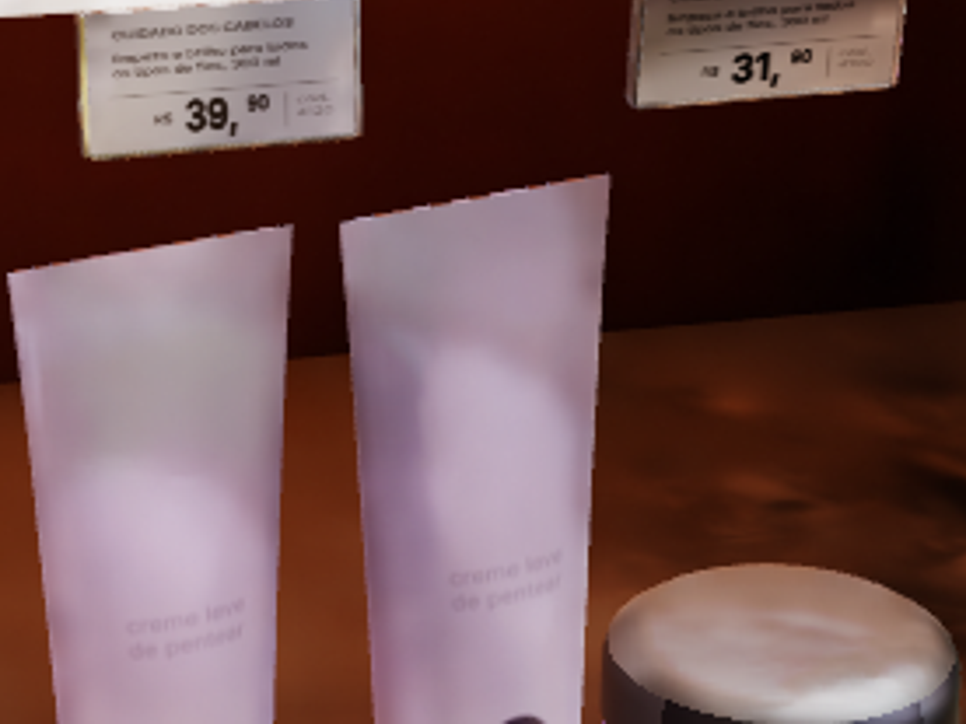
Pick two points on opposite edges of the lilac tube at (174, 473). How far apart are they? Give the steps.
Actual size ≈ 6.3 cm
Edge pixels: (31, 473), (280, 473)
Size in pixels = 280 − 31 = 249 px
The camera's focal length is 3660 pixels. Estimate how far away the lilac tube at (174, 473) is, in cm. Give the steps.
Distance from the camera = focal length × actual size ÷ size in pixels = 3660 × 6.3 ÷ 249 = 92.6 cm
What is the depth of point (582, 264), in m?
0.893
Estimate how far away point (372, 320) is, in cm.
87.3
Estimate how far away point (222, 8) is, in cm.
82.2
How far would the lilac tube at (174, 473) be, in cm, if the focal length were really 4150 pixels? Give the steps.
Distance from the camera = focal length × actual size ÷ size in pixels = 4150 × 6.3 ÷ 249 = 105.0 cm
